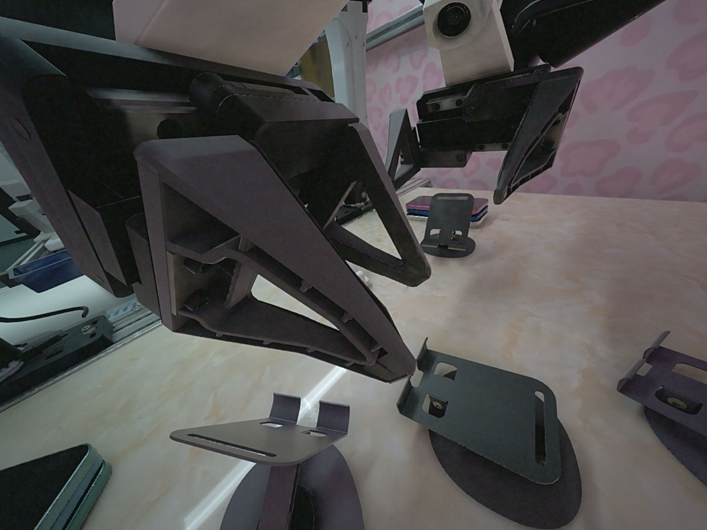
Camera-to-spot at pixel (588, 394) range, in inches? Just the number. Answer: 6.1
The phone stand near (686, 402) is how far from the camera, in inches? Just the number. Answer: 5.1
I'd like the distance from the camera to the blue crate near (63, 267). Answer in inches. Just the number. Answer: 17.7
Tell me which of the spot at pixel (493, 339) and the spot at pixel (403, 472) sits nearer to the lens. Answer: spot at pixel (403, 472)
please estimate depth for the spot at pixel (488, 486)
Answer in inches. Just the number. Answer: 4.8
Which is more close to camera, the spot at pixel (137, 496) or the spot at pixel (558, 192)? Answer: spot at pixel (137, 496)
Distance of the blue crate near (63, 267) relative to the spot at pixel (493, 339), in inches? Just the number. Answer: 31.2
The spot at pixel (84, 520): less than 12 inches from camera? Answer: yes
